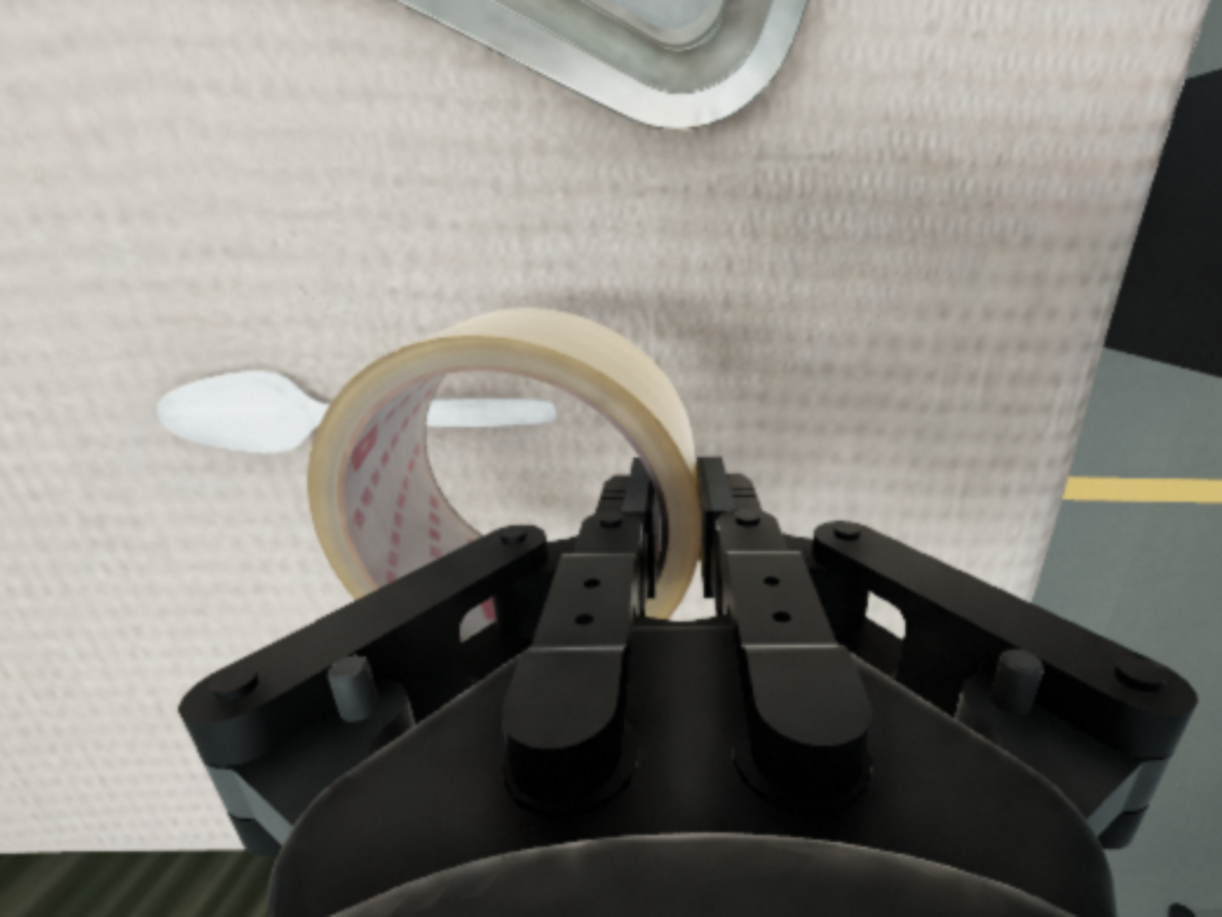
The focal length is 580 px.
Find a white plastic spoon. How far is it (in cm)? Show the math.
Pixel: (233, 399)
Edge pixels: (243, 372), (243, 450)
Span in pixels = 450 − 372 = 78 px
Actual span ≈ 2.9 cm
Depth = focal length × actual span / span in pixels = 580 × 2.9 / 78 = 21.6 cm
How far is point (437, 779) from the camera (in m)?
0.063
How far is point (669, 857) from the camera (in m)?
0.028
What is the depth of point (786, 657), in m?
0.067
